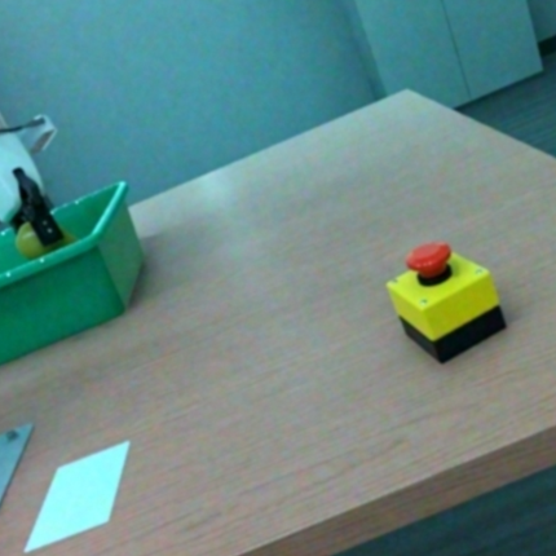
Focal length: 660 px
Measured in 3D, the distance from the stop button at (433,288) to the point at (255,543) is 9 inches.
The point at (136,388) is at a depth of 29 inches.
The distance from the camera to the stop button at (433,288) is 21 inches.
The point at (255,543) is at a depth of 18 inches.
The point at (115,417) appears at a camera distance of 27 inches.
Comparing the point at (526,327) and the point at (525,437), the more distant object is the point at (526,327).
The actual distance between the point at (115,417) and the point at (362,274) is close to 12 inches.
